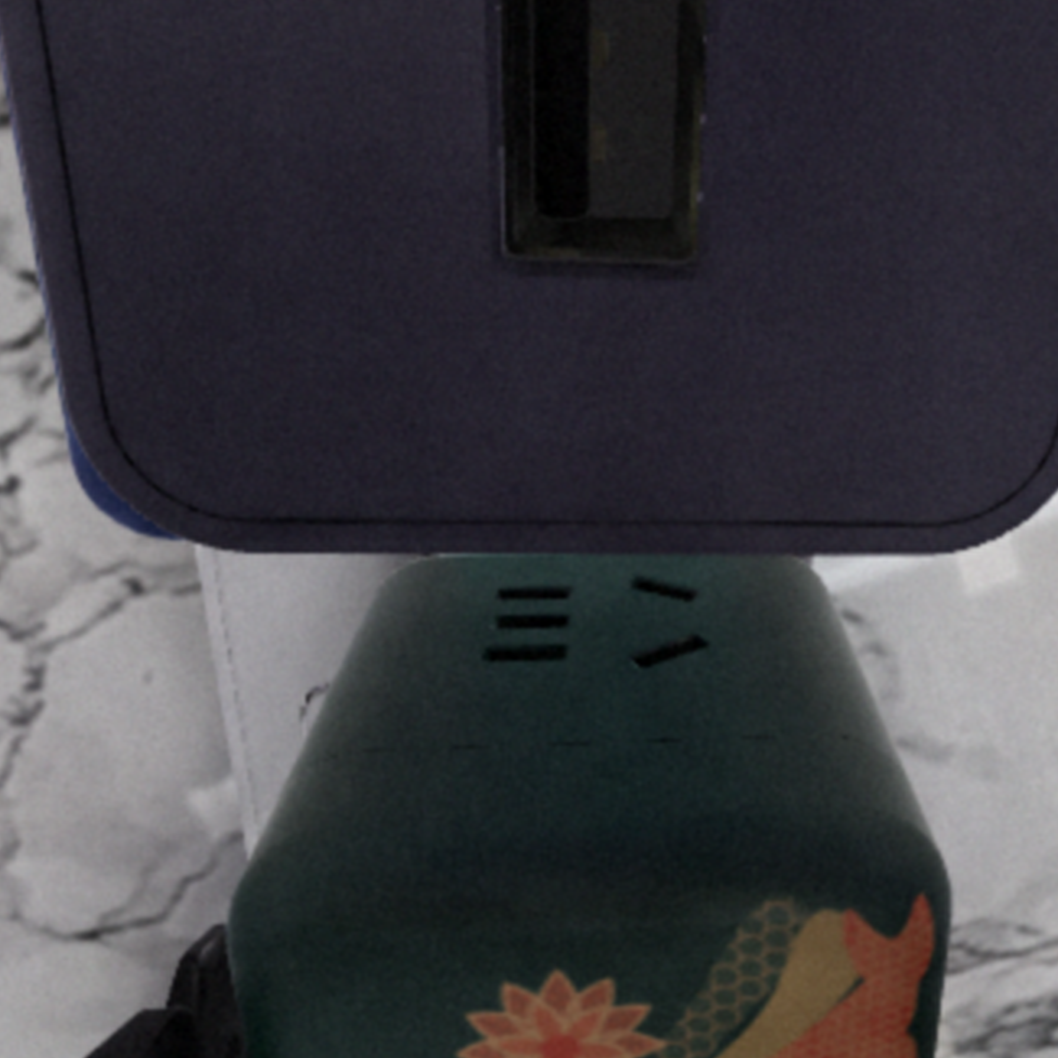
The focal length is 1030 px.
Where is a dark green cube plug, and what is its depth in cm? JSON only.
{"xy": [574, 874], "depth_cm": 7.6}
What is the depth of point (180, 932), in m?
0.186
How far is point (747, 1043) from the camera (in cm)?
8.1
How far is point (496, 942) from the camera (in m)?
0.076
